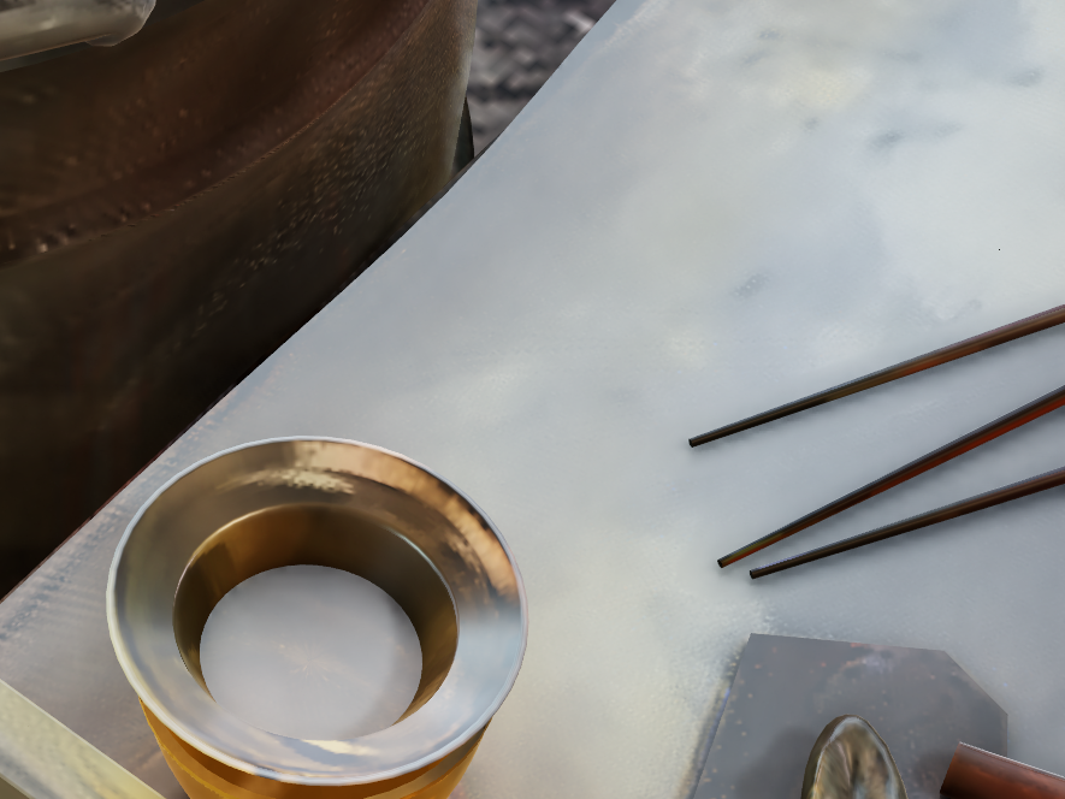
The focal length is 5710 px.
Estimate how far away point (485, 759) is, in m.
2.009
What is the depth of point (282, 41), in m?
2.239
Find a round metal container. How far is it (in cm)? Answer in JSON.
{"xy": [243, 557], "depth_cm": 198.6}
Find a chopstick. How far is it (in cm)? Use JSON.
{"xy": [1007, 490], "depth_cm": 207.5}
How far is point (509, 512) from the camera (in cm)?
207.7
